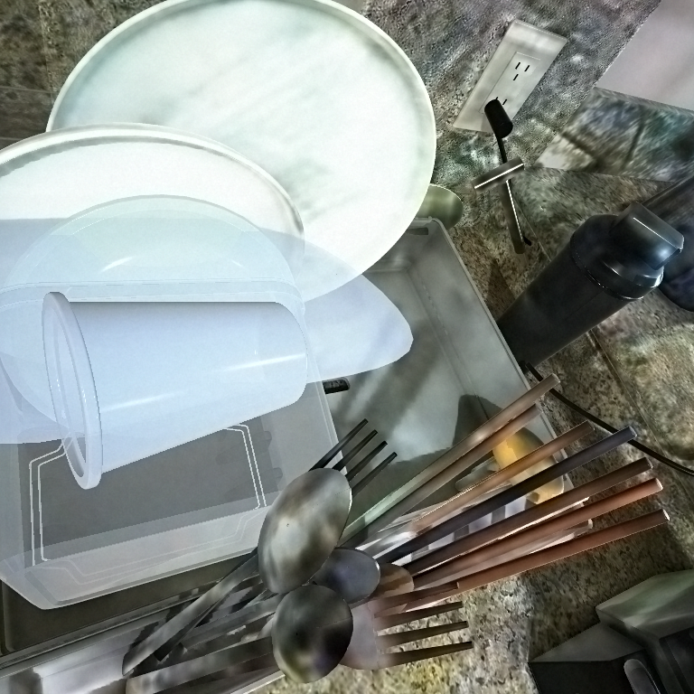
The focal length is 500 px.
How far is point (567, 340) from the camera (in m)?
0.527
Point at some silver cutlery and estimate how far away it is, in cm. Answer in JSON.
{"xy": [309, 510], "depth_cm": 19.6}
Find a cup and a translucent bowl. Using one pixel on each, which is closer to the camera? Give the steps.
Cup: at (157, 378), depth ≈ 18.2 cm
Translucent bowl: at (136, 218), depth ≈ 27.3 cm
Compare the depths: 18.2 < 27.3
Answer: cup
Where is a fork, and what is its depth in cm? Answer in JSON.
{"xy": [361, 642], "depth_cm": 21.5}
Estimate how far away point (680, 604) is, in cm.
37.2
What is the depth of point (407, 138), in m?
0.365
